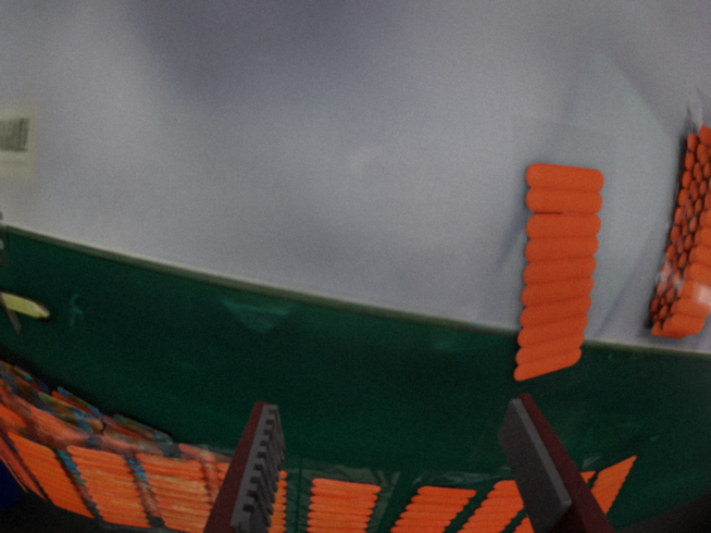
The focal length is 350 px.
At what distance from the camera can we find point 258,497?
66 mm

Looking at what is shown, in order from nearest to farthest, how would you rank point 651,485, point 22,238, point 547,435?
point 547,435
point 22,238
point 651,485

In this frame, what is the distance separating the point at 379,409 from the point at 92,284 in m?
0.243

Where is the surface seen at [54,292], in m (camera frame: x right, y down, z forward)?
(-0.260, 0.023, 0.220)

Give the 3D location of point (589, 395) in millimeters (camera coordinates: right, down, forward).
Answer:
(208, 115, 245)

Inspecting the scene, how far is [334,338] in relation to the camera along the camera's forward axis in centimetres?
22.6

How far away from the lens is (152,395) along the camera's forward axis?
0.807ft

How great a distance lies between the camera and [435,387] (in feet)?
0.781

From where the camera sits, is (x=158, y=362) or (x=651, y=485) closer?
(x=158, y=362)

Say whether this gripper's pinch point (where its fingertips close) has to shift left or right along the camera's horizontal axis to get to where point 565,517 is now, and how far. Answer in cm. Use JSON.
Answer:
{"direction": "right", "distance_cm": 3.8}

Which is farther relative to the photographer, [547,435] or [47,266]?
[47,266]

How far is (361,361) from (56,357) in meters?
0.296

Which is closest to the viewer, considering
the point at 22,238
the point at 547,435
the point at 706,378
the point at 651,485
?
the point at 547,435

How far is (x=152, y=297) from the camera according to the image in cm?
21.9

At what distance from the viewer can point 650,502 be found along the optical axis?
1.081 feet

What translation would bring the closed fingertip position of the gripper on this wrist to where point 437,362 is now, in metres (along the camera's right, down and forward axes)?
(0.045, 0.018, 0.134)

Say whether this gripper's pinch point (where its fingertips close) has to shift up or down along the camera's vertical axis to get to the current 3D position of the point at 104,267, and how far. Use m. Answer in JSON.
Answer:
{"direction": "up", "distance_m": 0.048}

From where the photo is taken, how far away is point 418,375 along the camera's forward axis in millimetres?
235

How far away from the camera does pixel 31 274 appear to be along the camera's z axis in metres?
0.215

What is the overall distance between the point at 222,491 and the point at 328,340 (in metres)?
0.163

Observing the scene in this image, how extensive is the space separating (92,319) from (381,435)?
25.5 cm

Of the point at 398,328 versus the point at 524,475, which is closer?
the point at 524,475

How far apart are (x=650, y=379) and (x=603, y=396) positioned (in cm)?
6.6

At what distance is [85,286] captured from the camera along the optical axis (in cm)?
21.7

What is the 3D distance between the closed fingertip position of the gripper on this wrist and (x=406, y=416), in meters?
0.165

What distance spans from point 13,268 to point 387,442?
1.239 feet

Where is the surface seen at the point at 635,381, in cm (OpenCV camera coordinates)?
(26.8, 11.0, 24.4)
